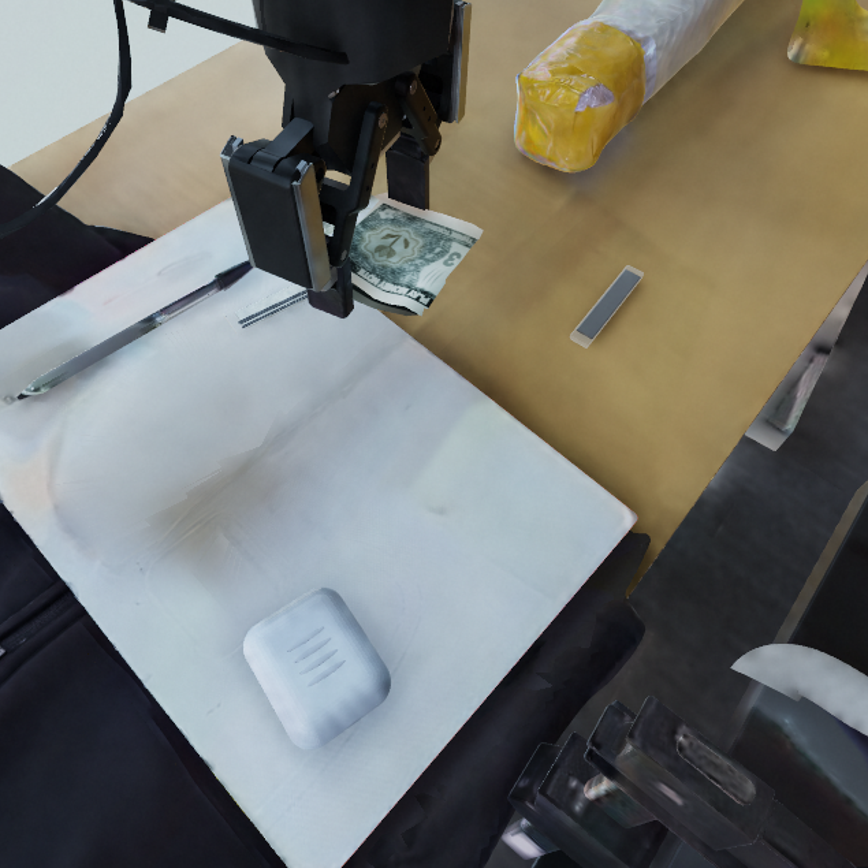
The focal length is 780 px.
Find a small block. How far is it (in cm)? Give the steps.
Location: (306, 667)
Endpoints: (279, 609), (352, 724)
Span in pixels = √((352 − 279)² + (724 − 609)²) = 136 px
Physical span ≈ 5.1 cm
Depth = focal length × physical span / span in pixels = 780 × 5.1 / 136 = 29.2 cm
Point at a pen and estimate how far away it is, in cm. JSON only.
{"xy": [47, 383], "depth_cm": 38.3}
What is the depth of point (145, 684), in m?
0.306
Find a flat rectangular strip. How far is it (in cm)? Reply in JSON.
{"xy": [276, 305], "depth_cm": 42.2}
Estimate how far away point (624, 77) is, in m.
0.497
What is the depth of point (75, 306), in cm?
42.0
